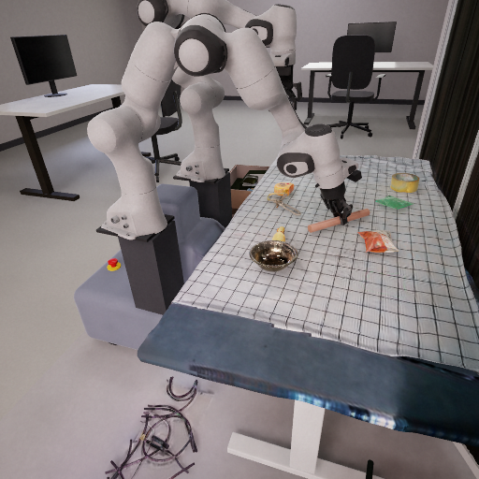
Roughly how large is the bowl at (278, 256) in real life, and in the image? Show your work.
Actual size: about 12.7 cm
Opposite edges: (250, 256), (297, 256)
Apparent size = 297 - 250 = 47 px
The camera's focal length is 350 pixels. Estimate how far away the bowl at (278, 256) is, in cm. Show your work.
Depth = focal length * actual size / apparent size = 350 * 12.7 / 47 = 94.6 cm
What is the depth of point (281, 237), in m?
1.044
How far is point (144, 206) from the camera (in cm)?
108.9
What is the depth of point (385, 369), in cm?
66.7
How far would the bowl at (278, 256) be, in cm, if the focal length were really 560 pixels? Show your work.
Depth = focal length * actual size / apparent size = 560 * 12.7 / 47 = 151.3 cm
